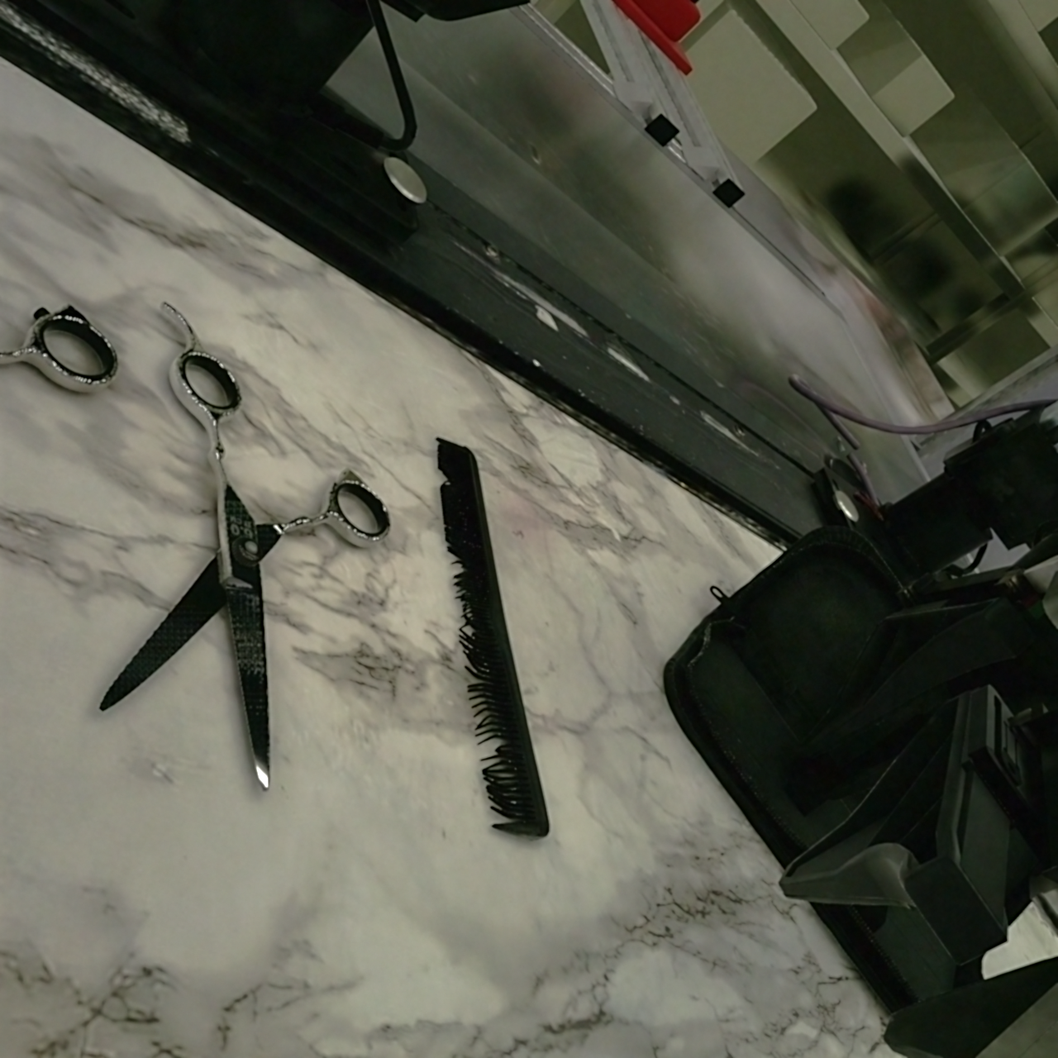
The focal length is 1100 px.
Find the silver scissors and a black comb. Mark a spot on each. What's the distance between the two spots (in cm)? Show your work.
Silver scissors: pixel (64, 323), depth ≈ 32.3 cm
Black comb: pixel (470, 526), depth ≈ 43.1 cm
Difference in the image plane ≈ 12.8 cm
Depth difference = 43.1 − 32.3 = 10.8 cm
Straight-line distance = √(difference in the image plane² + depth difference²) = √(12.8² + 10.8²) = 16.7 cm
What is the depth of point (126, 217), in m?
0.383
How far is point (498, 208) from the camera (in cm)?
65.8
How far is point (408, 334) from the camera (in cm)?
48.9
